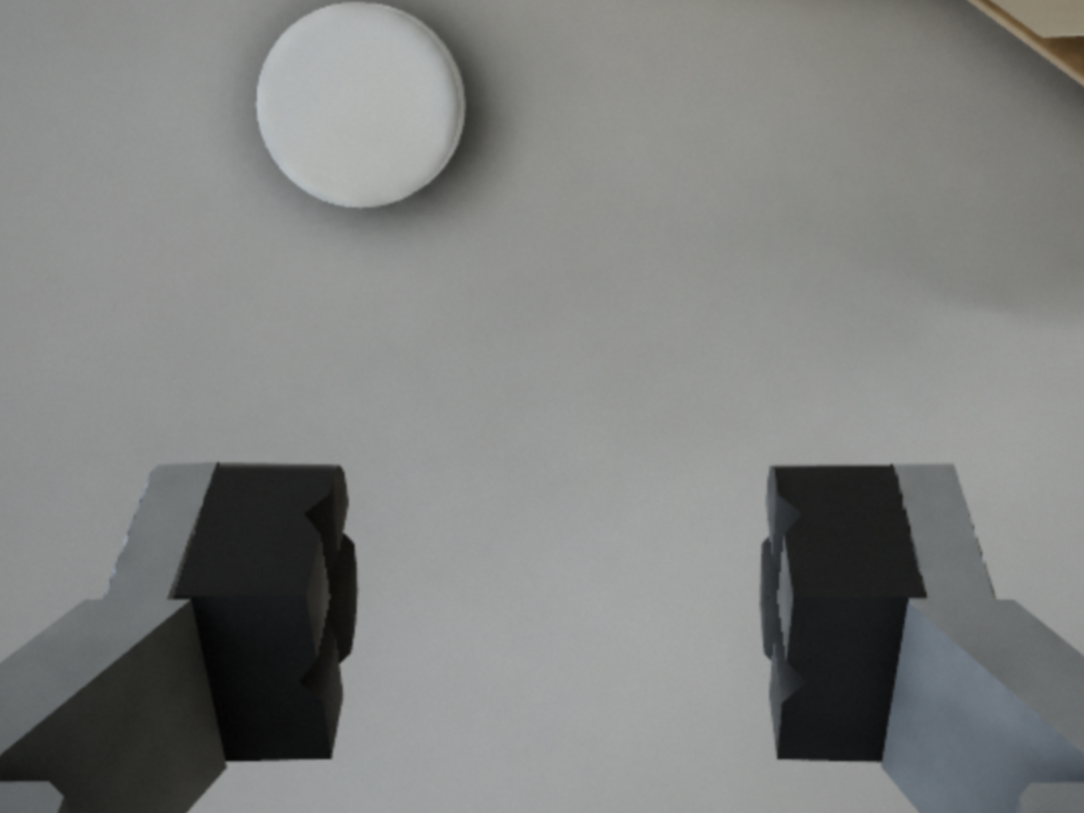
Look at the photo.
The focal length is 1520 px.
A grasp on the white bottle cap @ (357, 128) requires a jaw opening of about 29 mm.
